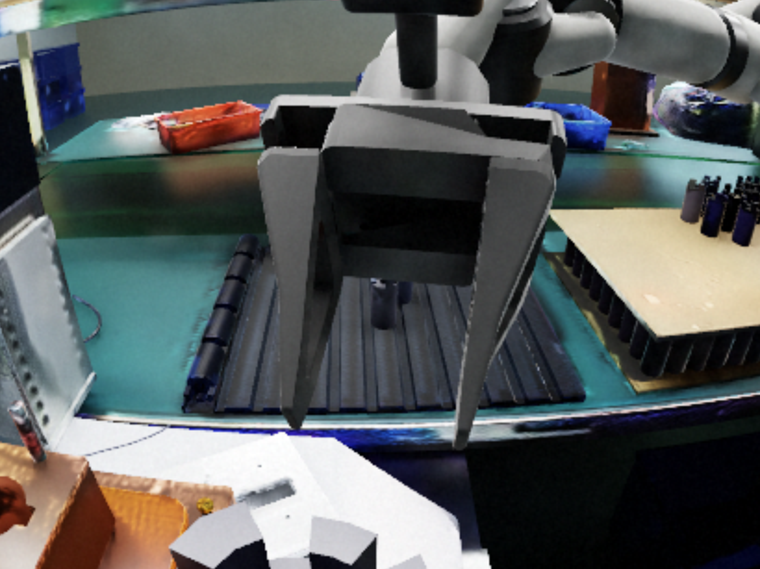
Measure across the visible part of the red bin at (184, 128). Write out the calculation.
Physical size ~ 24.2 cm
Edges: (159, 136), (259, 117)
Size in the image = sqrt((259 - 159)**2 + (136 - 117)**2) = 102 px
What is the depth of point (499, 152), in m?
0.160
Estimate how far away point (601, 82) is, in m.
1.358
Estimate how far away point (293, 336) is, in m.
0.150
